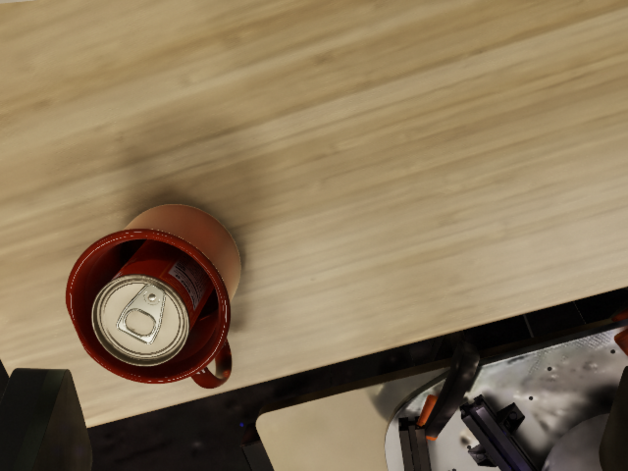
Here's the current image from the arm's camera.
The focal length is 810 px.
Is the surface at (586, 348) or the surface at (82, 372) the nearer one? Answer in JSON.
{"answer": "surface at (82, 372)"}
Which is farther away in this picture, the surface at (82, 220) or the surface at (569, 388)? Answer in JSON.
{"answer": "surface at (569, 388)"}
How far off is the surface at (324, 44) from whoever took this picture (mm)? Answer in JSON.
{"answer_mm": 469}
How far does the surface at (47, 42) lie from the point of view of this shot (mm)? Answer in JSON.
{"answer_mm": 482}
Please report the distance between the lens and the surface at (99, 53). Give it in mm. Answer in JSON.
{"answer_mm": 482}
Measure how far the surface at (324, 44) and the surface at (82, 372) are from each other. Give it in mm. Answer in JSON.
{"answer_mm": 273}
